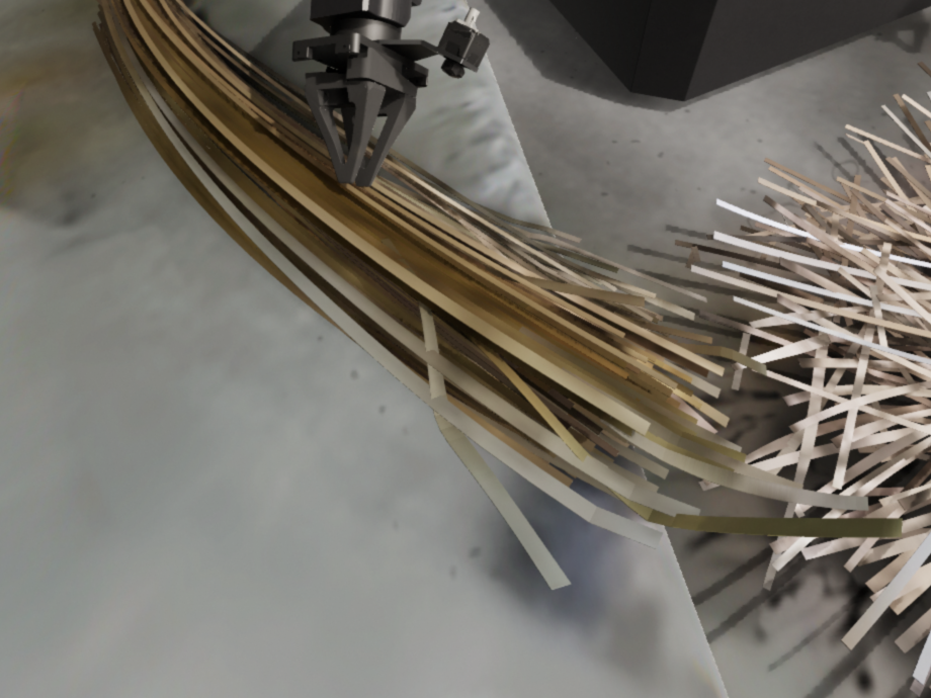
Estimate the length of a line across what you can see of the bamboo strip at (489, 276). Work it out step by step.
Actual size ≈ 28.8 cm
Edges: (345, 188), (675, 389)
Size in the image = √((675 − 345)² + (389 − 188)²) = 386 px
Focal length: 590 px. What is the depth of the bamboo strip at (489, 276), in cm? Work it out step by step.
Depth = focal length × actual size / size in the image = 590 × 28.8 / 386 = 44.0 cm
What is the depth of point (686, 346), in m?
0.444
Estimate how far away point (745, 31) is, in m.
0.892
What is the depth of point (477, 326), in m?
0.376
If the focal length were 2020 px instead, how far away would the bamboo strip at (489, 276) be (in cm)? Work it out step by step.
Depth = focal length × actual size / size in the image = 2020 × 28.8 / 386 = 150.7 cm
